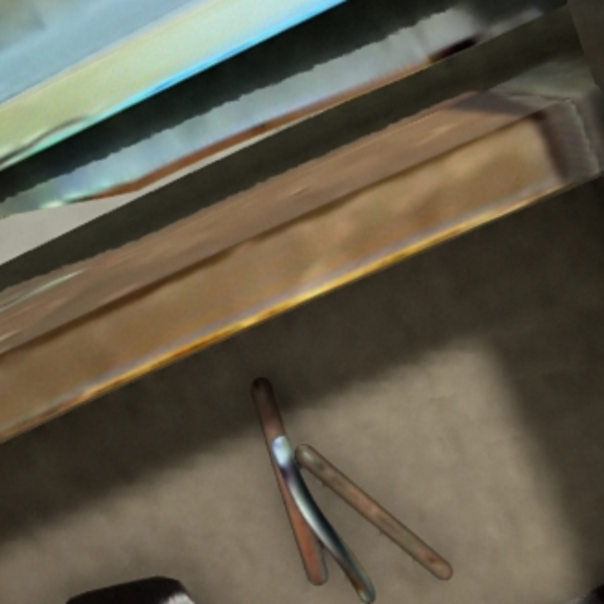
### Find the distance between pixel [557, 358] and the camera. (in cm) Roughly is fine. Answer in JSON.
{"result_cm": 26}

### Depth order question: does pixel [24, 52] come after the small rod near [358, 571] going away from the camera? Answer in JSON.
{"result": false}

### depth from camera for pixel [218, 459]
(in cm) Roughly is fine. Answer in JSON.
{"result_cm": 27}

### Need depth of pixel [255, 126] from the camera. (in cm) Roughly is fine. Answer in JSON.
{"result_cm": 18}

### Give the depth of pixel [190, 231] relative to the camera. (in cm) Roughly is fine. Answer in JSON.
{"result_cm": 19}

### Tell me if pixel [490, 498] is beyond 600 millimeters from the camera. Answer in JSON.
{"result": false}

